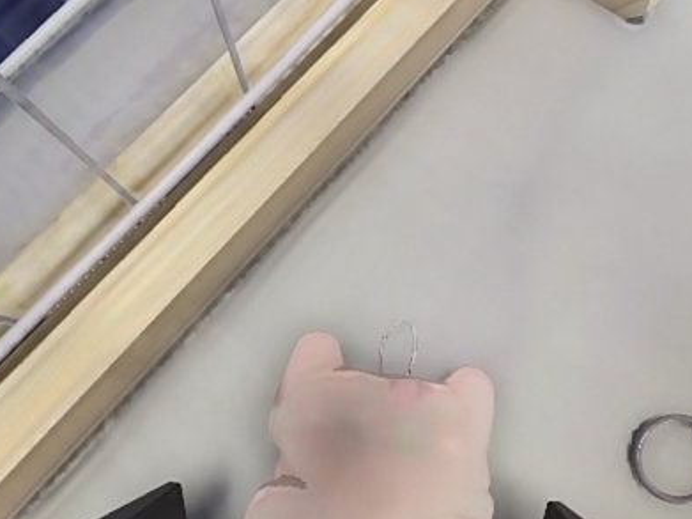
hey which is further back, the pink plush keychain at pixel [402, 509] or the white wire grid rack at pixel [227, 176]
the white wire grid rack
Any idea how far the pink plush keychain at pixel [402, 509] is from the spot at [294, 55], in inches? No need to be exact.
6 inches
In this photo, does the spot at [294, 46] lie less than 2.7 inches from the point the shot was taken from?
nope
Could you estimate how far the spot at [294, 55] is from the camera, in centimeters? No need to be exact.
16 centimeters
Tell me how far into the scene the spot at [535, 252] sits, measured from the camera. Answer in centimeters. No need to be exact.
17 centimeters
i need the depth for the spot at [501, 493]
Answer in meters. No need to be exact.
0.14 meters
